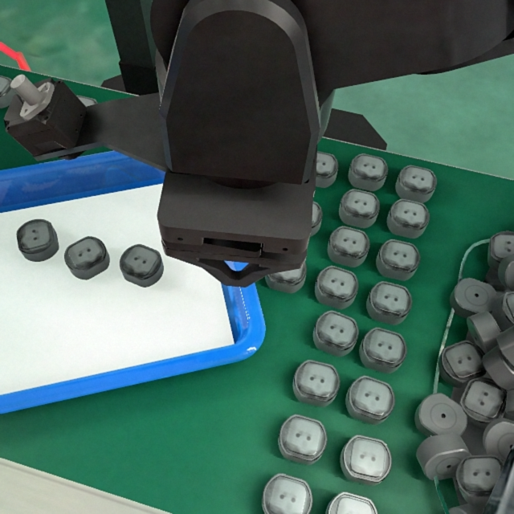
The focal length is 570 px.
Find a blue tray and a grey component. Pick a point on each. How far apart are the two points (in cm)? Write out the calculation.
Blue tray: at (246, 312), depth ≈ 35.7 cm
Grey component: at (334, 291), depth ≈ 37.4 cm
Difference across the image ≈ 5.9 cm
Depth difference = 37.4 - 35.7 = 1.7 cm
Distance = √(difference across the image² + depth difference²) = √(5.9² + 1.7²) = 6.1 cm
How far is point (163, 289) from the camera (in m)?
0.386
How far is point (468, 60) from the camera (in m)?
0.187
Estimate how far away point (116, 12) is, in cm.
67.0
